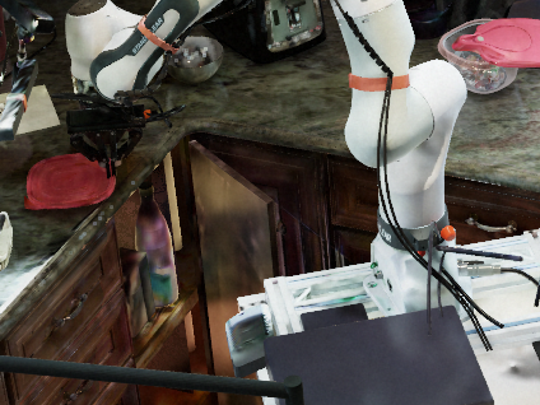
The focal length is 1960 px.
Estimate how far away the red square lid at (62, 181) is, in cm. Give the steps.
Actual span ≈ 15.5 cm
Opposite edges: (26, 185), (114, 176)
Span in pixels = √((114 − 26)² + (185 − 176)²) = 88 px
Distance = focal length × actual span ÷ span in pixels = 1960 × 15.5 ÷ 88 = 345.2 cm
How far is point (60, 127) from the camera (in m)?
3.714
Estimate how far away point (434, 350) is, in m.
3.114
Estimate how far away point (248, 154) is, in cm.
375.5
